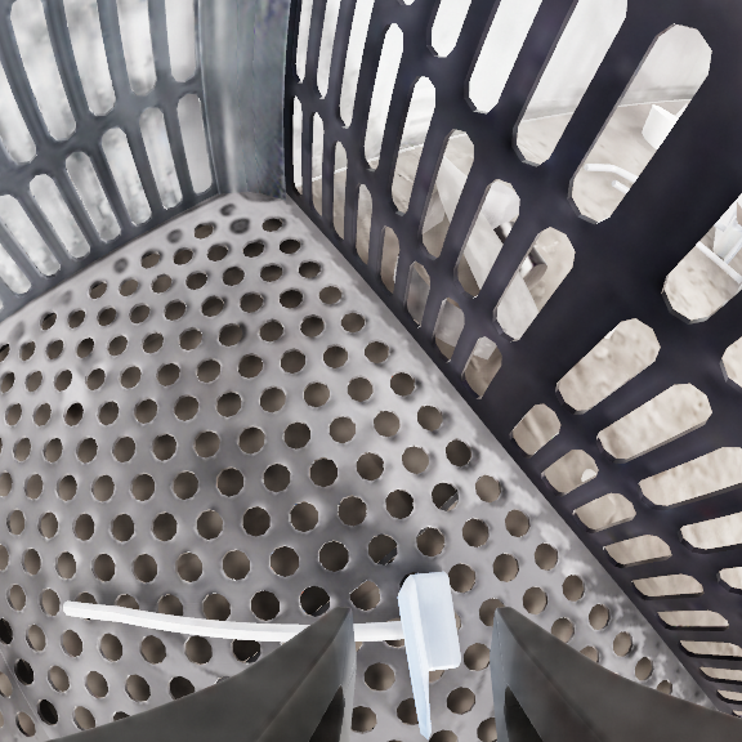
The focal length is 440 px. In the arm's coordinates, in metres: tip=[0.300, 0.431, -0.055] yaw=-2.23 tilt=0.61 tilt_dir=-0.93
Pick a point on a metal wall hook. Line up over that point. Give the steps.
Metal wall hook: pixel (439, 646)
Where the gripper would land: (417, 631)
Offset right in the picture: about 0.011 m
Offset up in the picture: about -0.007 m
Picture right, in the arm's axes = (cos(yaw), sin(yaw)) = (cos(-2.23), sin(-2.23)) = (-0.612, -0.790)
Picture up, in the arm's axes = (-sin(yaw), cos(yaw)) = (0.790, -0.612)
Move = offset right * picture right + offset up * picture up = 0.011 * (-0.612, -0.790) + (-0.007) * (0.790, -0.612) = (-0.012, -0.004) m
Goal = tip + move = (0.300, 0.431) + (-0.012, -0.004) = (0.288, 0.427) m
Distance to move = sqrt((-0.012)^2 + (-0.004)^2) = 0.013 m
Already lined up (within 0.02 m)? 0.013 < 0.02, so yes
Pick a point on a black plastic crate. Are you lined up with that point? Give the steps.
Black plastic crate: pixel (249, 130)
Where the gripper would land: (417, 631)
Offset right in the picture: about -0.063 m
Offset up in the picture: about 0.158 m
Picture right, in the arm's axes = (cos(yaw), sin(yaw)) = (cos(-2.23), sin(-2.23)) = (-0.612, -0.790)
Picture up, in the arm's axes = (-sin(yaw), cos(yaw)) = (0.790, -0.612)
Move = offset right * picture right + offset up * picture up = -0.063 * (-0.612, -0.790) + 0.158 * (0.790, -0.612) = (0.163, -0.047) m
Goal = tip + move = (0.300, 0.431) + (0.163, -0.047) = (0.463, 0.384) m
Distance to move = sqrt(0.163^2 + (-0.047)^2) = 0.170 m
Lined up (within 0.02 m)? 0.170 >= 0.02, so no
